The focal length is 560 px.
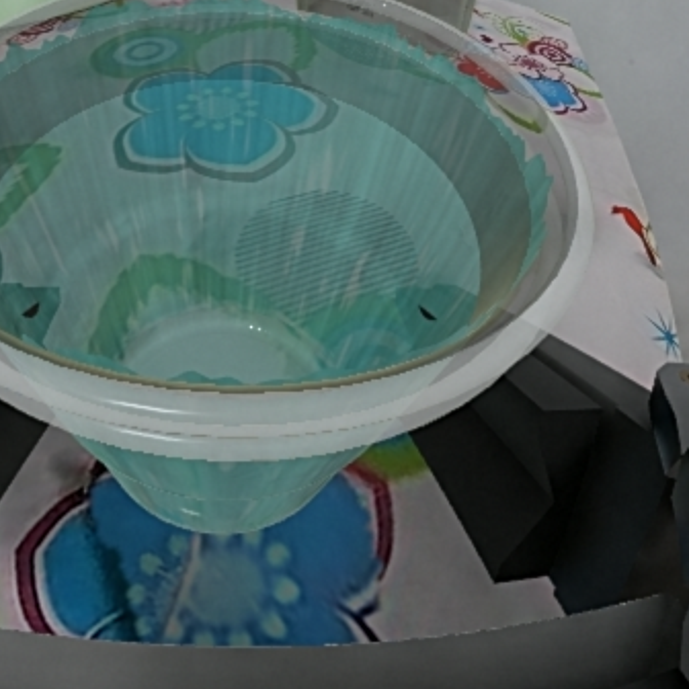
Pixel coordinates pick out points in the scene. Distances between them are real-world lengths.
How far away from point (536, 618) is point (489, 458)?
7.0 centimetres

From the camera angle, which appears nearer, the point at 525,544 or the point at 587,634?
the point at 587,634

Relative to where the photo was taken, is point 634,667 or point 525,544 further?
point 525,544

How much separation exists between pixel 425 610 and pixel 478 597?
0.013 m

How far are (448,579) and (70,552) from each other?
0.083 metres

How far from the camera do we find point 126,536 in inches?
4.27

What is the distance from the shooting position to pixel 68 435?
119 millimetres

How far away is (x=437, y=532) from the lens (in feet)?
0.401

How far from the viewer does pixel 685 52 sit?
1.134ft

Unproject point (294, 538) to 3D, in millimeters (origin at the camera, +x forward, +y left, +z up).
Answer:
(116, 10, -42)

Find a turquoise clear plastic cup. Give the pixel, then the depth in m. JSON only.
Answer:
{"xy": [78, 179], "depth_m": 0.082}

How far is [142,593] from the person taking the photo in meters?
0.102

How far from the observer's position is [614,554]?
49 millimetres

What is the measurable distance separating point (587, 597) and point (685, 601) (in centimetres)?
1.2

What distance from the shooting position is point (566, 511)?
0.057 metres

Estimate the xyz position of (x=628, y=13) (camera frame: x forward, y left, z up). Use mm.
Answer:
(335, -228, 239)

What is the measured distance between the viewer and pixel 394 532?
0.396ft
